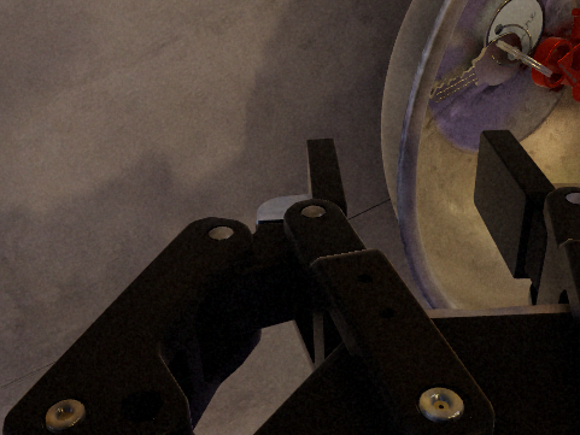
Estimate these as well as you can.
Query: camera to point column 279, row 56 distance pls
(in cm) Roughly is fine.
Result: Roughly 24 centimeters.
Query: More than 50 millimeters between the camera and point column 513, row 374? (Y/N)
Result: Y.
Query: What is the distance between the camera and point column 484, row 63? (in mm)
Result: Roughly 271 millimeters.
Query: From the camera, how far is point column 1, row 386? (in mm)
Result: Roughly 252 millimeters.
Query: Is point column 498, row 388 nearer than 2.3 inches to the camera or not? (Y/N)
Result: N.
